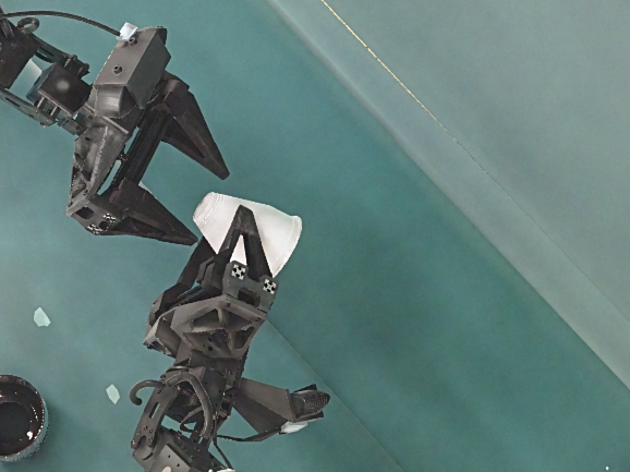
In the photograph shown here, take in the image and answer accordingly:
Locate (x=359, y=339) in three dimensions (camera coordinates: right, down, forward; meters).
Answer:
(0.043, 0.101, 1.393)

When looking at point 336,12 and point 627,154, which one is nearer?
point 627,154

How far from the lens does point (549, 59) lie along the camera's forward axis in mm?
1129

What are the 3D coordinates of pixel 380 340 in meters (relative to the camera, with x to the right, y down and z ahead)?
(0.064, 0.102, 1.394)

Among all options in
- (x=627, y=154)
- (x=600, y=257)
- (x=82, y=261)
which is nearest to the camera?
(x=627, y=154)

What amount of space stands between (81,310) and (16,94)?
0.233 metres

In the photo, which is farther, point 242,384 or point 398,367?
point 398,367

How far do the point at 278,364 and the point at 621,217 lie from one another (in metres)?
0.366

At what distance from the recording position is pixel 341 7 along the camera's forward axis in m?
1.387

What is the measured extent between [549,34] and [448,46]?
178mm

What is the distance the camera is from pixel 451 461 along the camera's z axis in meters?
1.368

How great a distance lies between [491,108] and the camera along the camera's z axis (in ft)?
4.209

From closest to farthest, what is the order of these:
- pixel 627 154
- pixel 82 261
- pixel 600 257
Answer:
pixel 627 154 → pixel 600 257 → pixel 82 261

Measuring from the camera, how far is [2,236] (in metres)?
1.394

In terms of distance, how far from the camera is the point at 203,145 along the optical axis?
1.234m

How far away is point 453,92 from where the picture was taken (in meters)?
1.322

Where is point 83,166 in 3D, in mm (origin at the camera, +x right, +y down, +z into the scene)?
(-190, -57, 1171)

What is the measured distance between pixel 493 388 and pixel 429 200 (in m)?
0.199

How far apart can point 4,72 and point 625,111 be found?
49.1 cm

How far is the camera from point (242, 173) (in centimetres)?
142.8

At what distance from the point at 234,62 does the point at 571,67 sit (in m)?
0.452

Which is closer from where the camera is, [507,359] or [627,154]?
[627,154]

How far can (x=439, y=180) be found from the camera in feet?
4.661
